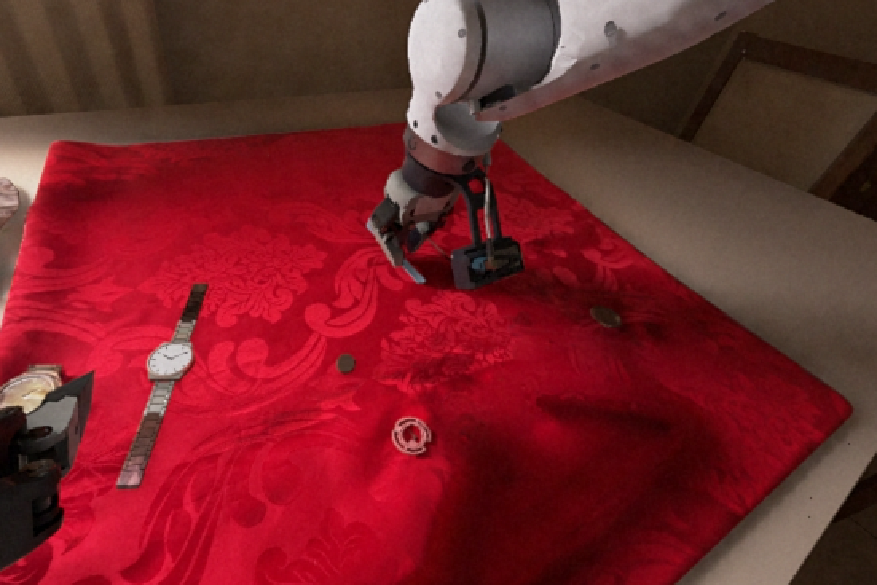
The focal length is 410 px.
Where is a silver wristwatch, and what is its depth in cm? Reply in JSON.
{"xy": [177, 353], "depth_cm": 35.9}
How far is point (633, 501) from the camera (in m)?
0.316
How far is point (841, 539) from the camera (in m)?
1.069
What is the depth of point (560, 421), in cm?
36.1
